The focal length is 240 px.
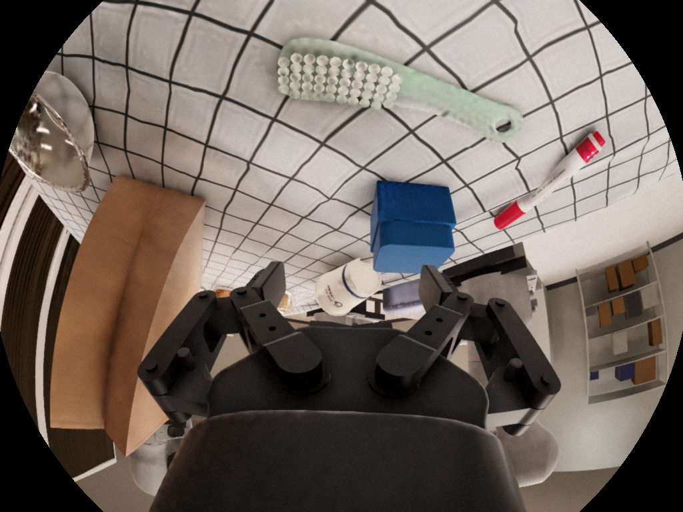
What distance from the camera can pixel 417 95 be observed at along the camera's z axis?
111 mm

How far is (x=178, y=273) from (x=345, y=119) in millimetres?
223

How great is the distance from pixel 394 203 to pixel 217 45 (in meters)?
0.16

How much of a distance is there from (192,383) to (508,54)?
20.4 cm

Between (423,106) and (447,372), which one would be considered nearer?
(447,372)

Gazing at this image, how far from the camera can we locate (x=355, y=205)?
22.5 cm

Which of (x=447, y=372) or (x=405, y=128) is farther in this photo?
(x=405, y=128)

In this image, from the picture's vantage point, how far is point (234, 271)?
440 millimetres

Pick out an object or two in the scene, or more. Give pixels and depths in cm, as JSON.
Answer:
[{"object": "small blue box", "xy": [405, 241], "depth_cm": 16.7}, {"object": "light green brush", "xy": [406, 88], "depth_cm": 10.8}, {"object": "silver metal bowl", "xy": [80, 180], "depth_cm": 11.1}, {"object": "white paper cup", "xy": [339, 299], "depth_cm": 33.6}]

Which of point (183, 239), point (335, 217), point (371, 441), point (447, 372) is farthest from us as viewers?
point (335, 217)

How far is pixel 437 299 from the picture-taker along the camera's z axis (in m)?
0.11

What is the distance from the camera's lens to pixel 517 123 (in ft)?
0.36

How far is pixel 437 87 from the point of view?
104 mm

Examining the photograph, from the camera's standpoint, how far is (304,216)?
245mm

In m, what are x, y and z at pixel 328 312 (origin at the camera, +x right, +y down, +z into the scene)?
(-0.020, 0.087, 0.365)

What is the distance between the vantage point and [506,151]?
0.14m

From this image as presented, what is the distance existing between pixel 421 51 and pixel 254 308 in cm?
14.4

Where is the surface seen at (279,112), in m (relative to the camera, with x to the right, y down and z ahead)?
(-0.039, -0.091, 0.131)
